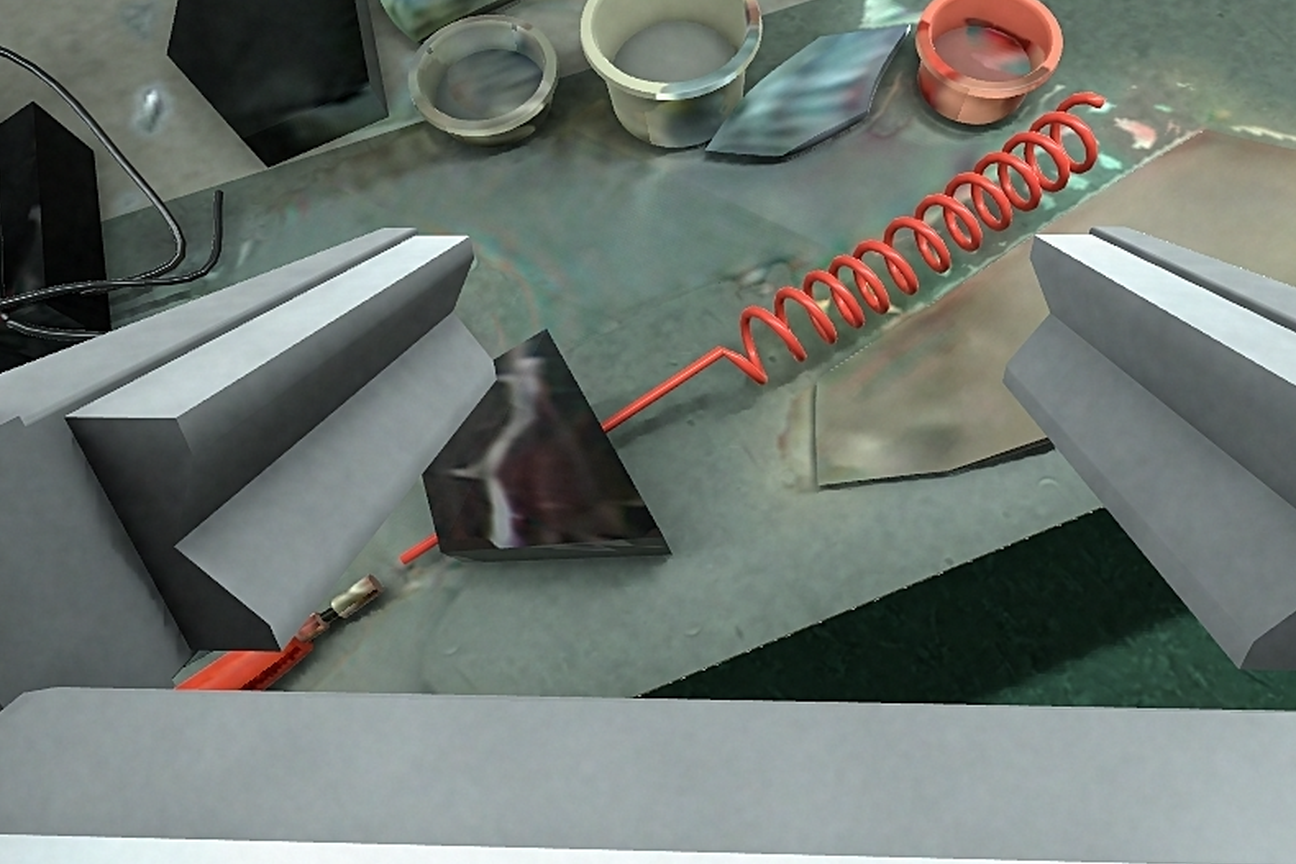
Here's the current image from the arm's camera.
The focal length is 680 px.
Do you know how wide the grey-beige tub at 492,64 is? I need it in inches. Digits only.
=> 5.9
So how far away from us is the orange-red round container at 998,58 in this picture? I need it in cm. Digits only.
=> 68.7
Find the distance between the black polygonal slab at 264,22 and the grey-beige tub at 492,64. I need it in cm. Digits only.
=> 24.0
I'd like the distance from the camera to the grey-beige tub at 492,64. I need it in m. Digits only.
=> 0.708
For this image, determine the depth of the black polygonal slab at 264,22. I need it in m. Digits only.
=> 0.706
